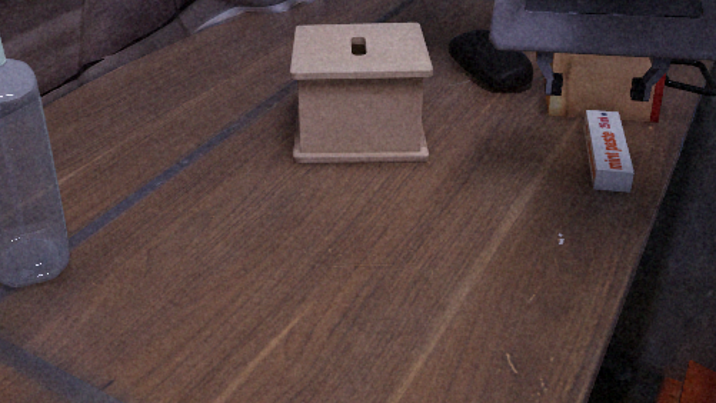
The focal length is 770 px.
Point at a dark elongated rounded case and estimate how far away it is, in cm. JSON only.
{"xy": [472, 43], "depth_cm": 106.2}
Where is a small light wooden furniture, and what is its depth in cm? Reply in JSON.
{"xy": [346, 99], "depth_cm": 82.9}
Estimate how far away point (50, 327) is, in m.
0.637
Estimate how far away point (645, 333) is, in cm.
168.8
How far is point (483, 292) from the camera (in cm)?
64.7
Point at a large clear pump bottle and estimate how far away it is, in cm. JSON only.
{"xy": [12, 166], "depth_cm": 62.9}
